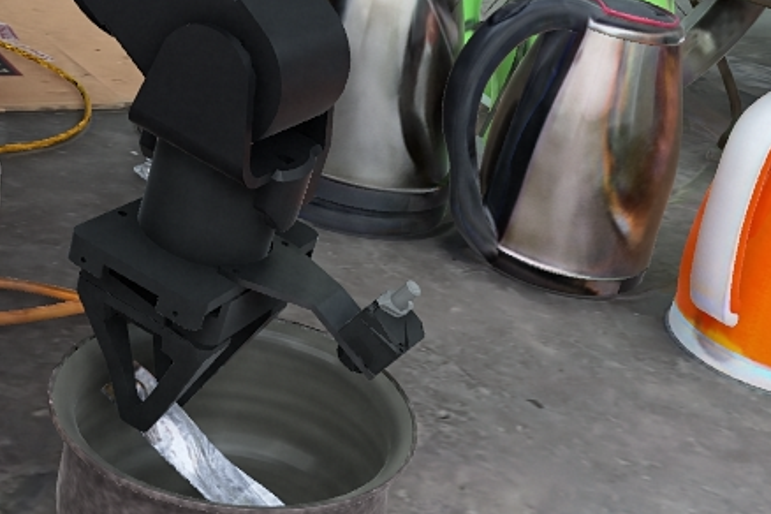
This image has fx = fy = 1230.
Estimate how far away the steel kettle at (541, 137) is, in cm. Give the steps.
Actual size ≈ 18.3 cm
Endpoints: (442, 128), (679, 150)
Size in the image = √((679 - 442)² + (150 - 128)²) = 238 px
Depth = focal length × actual size / size in the image = 1230 × 18.3 / 238 = 94.6 cm
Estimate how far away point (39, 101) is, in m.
1.041
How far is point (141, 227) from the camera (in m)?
0.516
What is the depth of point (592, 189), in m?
0.913
